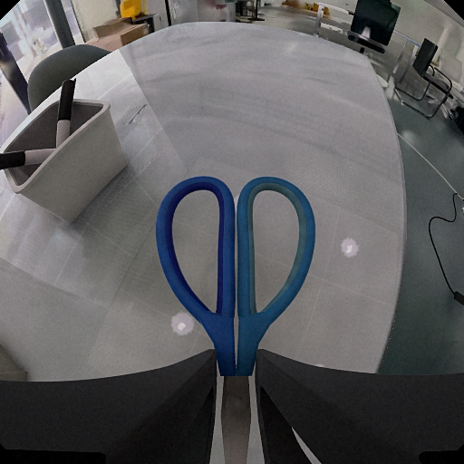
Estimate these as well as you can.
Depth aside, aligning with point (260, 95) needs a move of 3.6 cm right and 23.2 cm up.
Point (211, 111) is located 24.8 cm from the end effector's fingertips.
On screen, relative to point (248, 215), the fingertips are lower.
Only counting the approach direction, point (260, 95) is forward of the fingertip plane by 16.9 cm.
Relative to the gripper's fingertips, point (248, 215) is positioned 0.5 cm right, 5.5 cm up and 2.0 cm forward.
